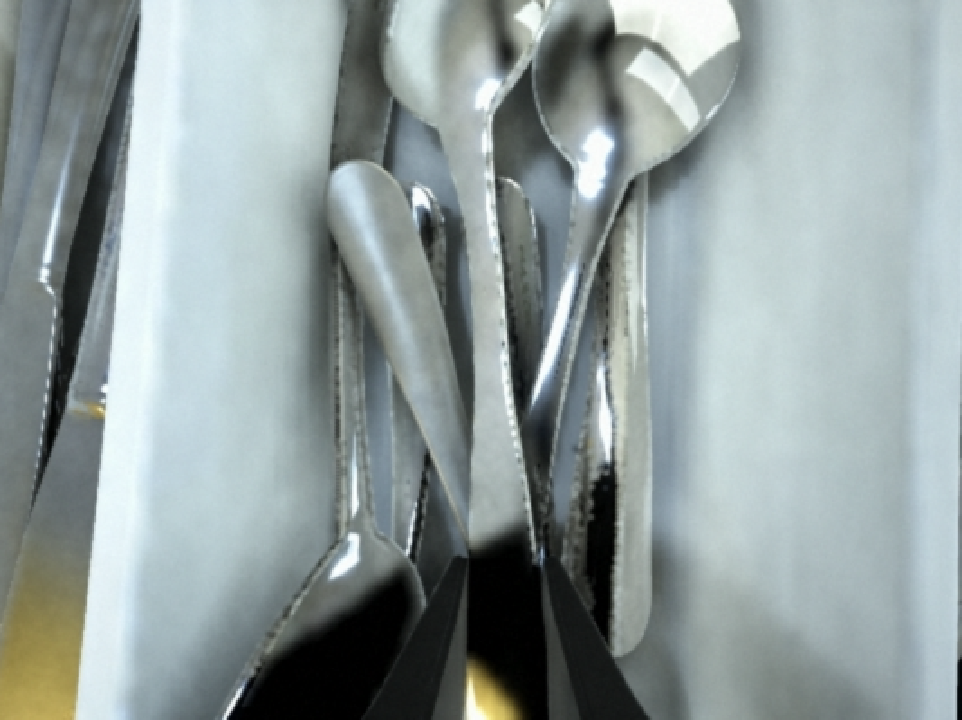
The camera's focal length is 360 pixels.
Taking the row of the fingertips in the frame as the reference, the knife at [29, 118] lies above it.
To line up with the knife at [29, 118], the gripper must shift left.
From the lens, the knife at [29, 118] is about 7.5 centimetres away.
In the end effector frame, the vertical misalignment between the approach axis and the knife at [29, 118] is 9.1 centimetres up.
